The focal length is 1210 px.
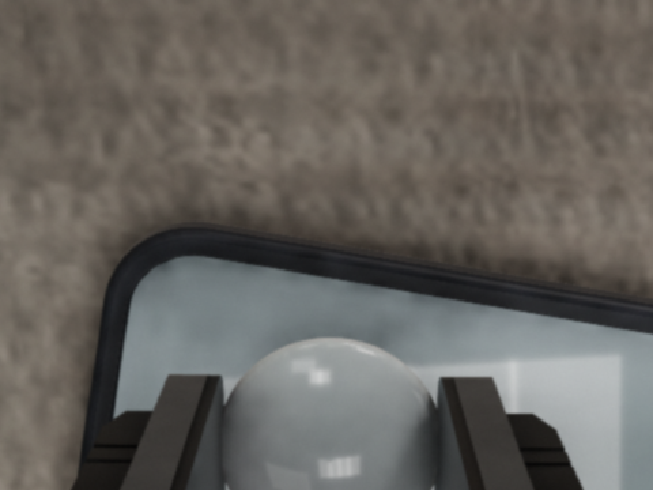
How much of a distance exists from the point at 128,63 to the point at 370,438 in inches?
2.57

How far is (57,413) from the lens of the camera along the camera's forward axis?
192 millimetres

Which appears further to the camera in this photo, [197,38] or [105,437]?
[197,38]

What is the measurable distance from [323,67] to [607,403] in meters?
0.067

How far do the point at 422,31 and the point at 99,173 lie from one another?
0.052 m

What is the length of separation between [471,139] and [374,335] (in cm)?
3.3

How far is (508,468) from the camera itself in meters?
0.128

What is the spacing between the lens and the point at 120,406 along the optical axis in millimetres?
186

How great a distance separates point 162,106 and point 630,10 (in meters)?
0.069

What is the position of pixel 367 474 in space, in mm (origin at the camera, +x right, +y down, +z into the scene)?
(5, 29, 155)

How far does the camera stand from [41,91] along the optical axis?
178 millimetres

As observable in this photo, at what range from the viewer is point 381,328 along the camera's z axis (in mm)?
182

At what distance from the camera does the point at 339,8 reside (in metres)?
0.174

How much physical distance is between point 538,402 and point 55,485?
0.256 feet

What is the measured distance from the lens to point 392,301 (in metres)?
0.181

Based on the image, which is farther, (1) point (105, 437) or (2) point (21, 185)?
(2) point (21, 185)

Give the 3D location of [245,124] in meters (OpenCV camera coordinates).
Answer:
(-0.012, -0.018, 0.179)

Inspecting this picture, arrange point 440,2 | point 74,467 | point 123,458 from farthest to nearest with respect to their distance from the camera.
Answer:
1. point 74,467
2. point 440,2
3. point 123,458

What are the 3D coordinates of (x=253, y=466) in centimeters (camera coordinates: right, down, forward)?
(-0.9, 2.8, 15.7)

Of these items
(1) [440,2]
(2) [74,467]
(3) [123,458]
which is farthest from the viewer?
(2) [74,467]

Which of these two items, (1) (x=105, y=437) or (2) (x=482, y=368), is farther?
(2) (x=482, y=368)

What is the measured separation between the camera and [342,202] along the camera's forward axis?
0.182 metres

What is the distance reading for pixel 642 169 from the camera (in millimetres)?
181
